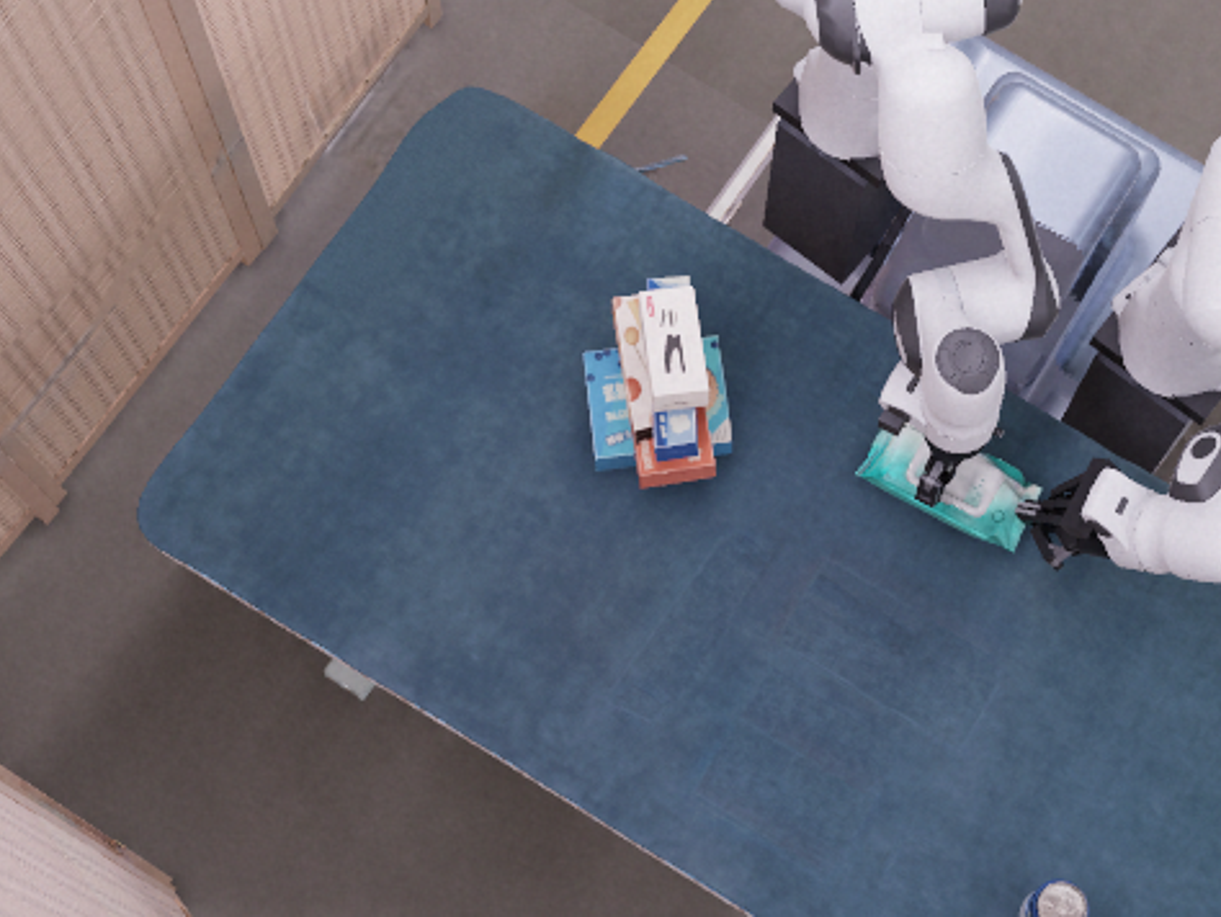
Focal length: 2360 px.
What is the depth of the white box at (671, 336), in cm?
267.0
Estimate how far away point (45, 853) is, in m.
2.34
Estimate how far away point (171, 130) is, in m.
3.16
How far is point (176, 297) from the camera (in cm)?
349.6
